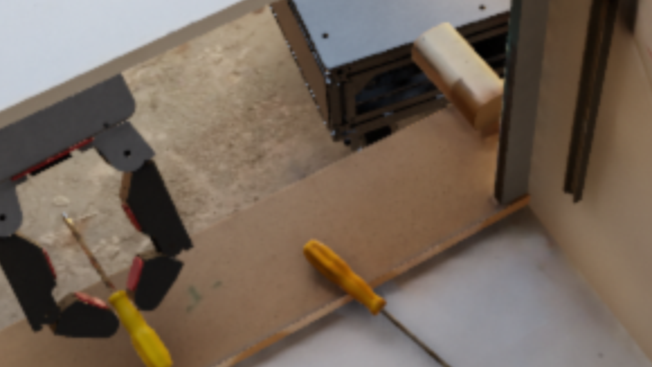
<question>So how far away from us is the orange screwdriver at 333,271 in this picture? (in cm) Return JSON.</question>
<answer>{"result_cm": 126}</answer>
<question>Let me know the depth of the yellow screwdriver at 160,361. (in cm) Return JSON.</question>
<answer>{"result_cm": 119}</answer>
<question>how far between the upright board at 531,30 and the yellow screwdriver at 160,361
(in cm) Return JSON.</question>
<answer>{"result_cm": 45}</answer>
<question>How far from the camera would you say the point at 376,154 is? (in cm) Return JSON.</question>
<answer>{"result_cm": 137}</answer>
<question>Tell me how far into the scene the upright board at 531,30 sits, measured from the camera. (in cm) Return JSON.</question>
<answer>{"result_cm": 110}</answer>
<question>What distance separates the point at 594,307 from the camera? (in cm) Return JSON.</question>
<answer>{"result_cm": 127}</answer>
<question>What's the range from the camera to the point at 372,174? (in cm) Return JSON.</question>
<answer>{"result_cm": 135}</answer>
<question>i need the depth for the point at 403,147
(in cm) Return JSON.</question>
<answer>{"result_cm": 137}</answer>
